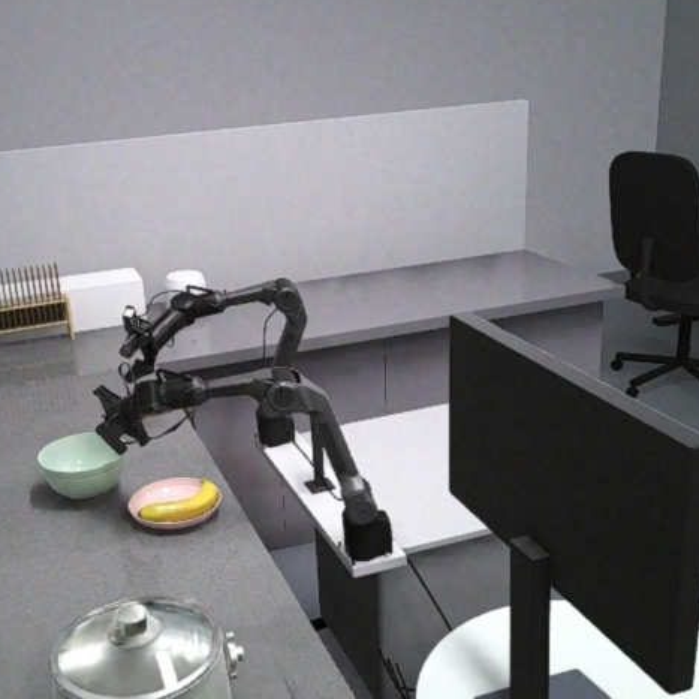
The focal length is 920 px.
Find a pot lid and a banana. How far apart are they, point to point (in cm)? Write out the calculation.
Pot lid: pixel (186, 638), depth: about 123.8 cm
Banana: pixel (156, 512), depth: about 179.5 cm
Offset across the image: about 11.7 cm
Depth offset = 179.5 - 123.8 = 55.7 cm
Straight-line distance = sqrt(offset across the image^2 + depth offset^2) = sqrt(11.7^2 + 55.7^2) = 56.9 cm
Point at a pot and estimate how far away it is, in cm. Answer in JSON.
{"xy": [213, 681], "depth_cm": 121.4}
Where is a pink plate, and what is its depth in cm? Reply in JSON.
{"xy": [169, 485], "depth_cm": 195.0}
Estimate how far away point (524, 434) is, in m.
1.288
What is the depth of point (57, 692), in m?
1.206
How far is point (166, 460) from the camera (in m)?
2.105
